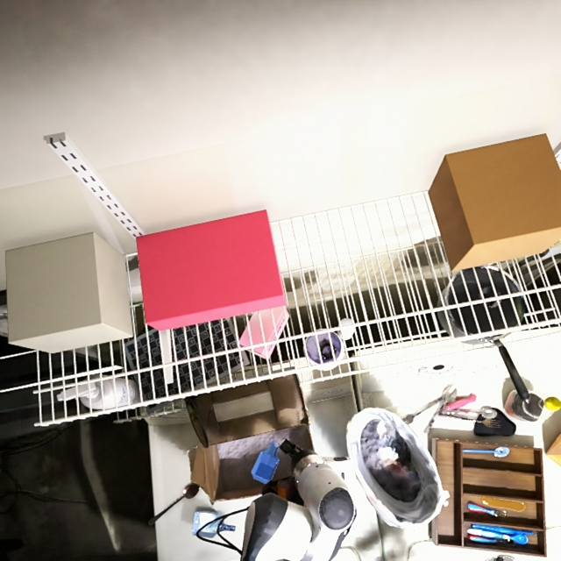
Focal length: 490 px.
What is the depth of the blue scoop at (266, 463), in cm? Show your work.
Physical span ≈ 10.7 cm
Edge pixels: (258, 481), (275, 447)
Span in pixels = sqrt((275 - 258)^2 + (481 - 447)^2) = 38 px
Distance = focal length * physical span / span in pixels = 490 * 10.7 / 38 = 138.0 cm
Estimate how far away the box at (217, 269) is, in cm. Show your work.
Physical span ≈ 26.1 cm
Edge pixels: (141, 285), (276, 257)
Span in pixels = sqrt((276 - 141)^2 + (285 - 257)^2) = 138 px
Distance = focal length * physical span / span in pixels = 490 * 26.1 / 138 = 92.7 cm
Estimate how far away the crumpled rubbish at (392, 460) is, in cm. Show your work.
Physical span ≈ 12.9 cm
Edge pixels: (370, 471), (409, 452)
Span in pixels = sqrt((409 - 370)^2 + (471 - 452)^2) = 43 px
Distance = focal length * physical span / span in pixels = 490 * 12.9 / 43 = 147.0 cm
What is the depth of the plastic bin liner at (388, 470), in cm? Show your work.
Physical span ≈ 19.3 cm
Edge pixels: (361, 486), (426, 449)
Span in pixels = sqrt((426 - 361)^2 + (486 - 449)^2) = 75 px
Distance = focal length * physical span / span in pixels = 490 * 19.3 / 75 = 126.1 cm
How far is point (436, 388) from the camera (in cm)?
156.5
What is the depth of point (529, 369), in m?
1.531
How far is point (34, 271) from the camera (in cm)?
88.2
